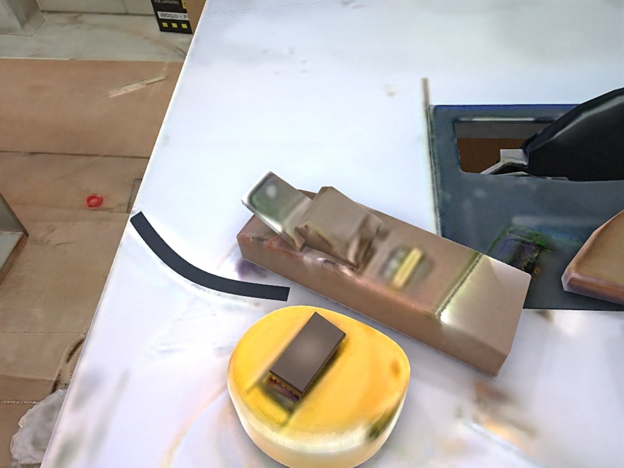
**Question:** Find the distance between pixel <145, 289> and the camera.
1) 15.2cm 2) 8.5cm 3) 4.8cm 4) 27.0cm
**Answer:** 4)

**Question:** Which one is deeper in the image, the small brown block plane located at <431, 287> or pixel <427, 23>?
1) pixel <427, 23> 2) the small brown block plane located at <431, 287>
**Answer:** 1)

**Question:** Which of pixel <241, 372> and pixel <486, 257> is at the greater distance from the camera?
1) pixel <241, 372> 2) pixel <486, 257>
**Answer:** 2)

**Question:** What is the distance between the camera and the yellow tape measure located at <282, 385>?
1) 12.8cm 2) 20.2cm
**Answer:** 2)

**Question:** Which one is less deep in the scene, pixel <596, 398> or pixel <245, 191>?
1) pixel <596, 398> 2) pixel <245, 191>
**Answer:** 1)

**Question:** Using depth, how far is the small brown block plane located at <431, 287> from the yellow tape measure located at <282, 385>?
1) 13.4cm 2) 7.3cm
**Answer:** 2)

